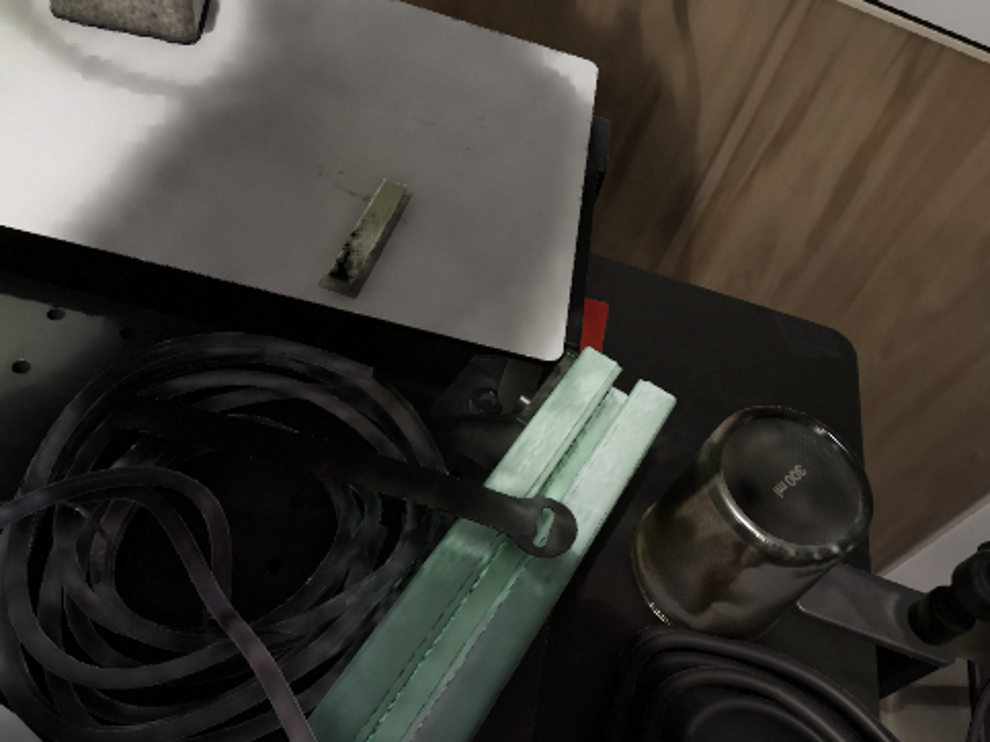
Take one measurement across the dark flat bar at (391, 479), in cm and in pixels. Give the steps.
Real span ≈ 14.8 cm
Opposite edges: (125, 396), (575, 537)
Span in the image = √((575 − 125)² + (537 − 396)²) = 472 px
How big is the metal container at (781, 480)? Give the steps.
Real span ≈ 9.2 cm
Opposite edges: (656, 617), (838, 435)
Span in the image = √((838 − 656)² + (617 − 435)²) = 257 px
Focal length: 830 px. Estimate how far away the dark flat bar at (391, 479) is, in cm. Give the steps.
Distance = focal length × real span / span in the image = 830 × 14.8 / 472 = 26.0 cm
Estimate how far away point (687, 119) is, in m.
0.696
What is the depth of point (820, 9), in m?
0.606
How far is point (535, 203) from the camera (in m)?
0.323
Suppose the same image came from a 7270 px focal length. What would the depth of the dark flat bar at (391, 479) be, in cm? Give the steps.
Distance = focal length × real span / span in the image = 7270 × 14.8 / 472 = 228.0 cm
